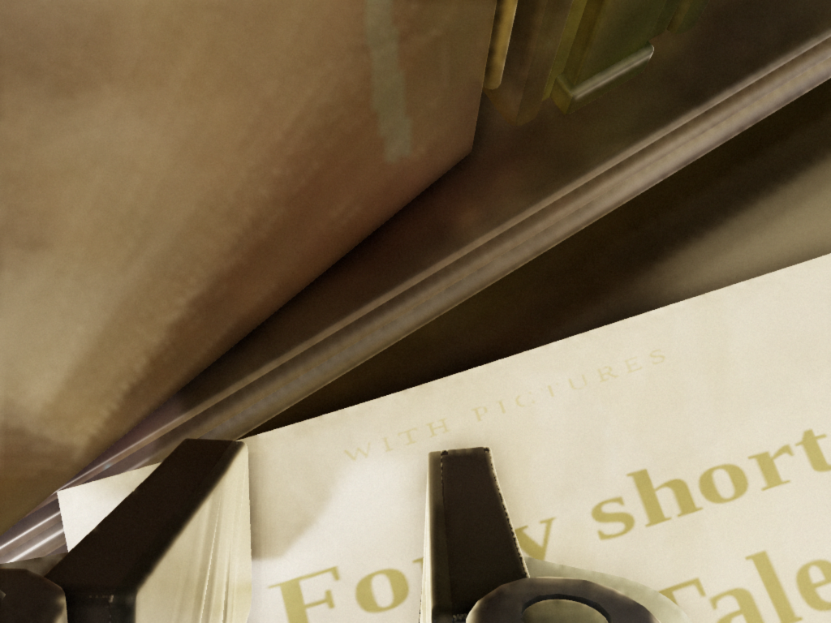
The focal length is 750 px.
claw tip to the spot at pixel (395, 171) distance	6 centimeters
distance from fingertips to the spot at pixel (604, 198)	8 centimeters
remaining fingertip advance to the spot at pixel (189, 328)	2 centimeters
